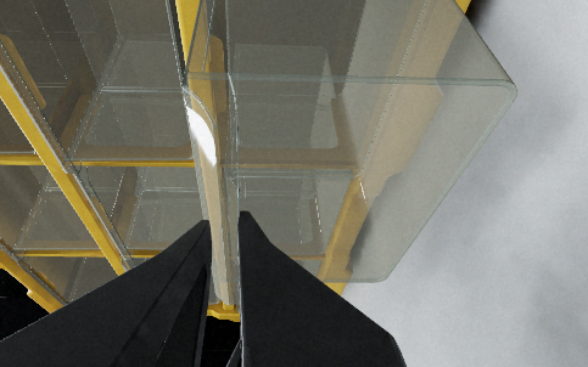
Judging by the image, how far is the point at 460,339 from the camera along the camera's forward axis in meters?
0.162

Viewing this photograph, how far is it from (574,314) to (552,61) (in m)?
0.073

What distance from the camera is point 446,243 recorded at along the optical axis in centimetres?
17.6

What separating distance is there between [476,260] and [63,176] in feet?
0.733

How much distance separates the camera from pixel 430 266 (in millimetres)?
190

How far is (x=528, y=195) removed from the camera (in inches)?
4.99

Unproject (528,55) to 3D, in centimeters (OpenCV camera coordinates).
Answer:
(7.4, -4.1, 12.8)

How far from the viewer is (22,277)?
1.001 ft

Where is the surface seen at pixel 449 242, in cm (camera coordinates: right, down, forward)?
(6.7, 2.7, 17.3)

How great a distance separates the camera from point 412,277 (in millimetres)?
210

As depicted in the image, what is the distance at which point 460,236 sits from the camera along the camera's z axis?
6.46 inches

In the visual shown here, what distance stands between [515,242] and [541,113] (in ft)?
0.139

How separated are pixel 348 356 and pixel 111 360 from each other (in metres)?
0.029

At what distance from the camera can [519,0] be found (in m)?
0.133

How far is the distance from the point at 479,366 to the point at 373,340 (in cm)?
13.1

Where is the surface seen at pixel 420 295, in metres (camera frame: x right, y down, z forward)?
(0.064, 0.059, 0.199)

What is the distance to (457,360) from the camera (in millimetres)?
165
